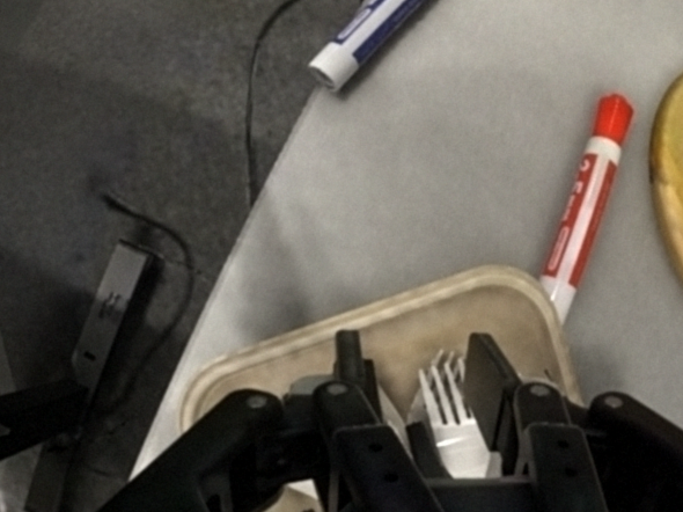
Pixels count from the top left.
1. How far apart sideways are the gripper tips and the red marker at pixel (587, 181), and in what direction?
93 millimeters right
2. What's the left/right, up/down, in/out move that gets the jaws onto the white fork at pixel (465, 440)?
34 millimeters right, then 60 millimeters down, then 40 millimeters forward
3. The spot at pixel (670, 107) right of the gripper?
yes
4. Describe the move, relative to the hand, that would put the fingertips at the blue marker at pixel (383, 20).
1 millimeter left, then 119 millimeters up, then 106 millimeters forward
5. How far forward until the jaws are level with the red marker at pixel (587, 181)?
79 millimeters
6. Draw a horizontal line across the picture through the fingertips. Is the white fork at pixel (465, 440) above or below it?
below
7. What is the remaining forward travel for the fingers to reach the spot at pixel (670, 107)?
97 millimeters
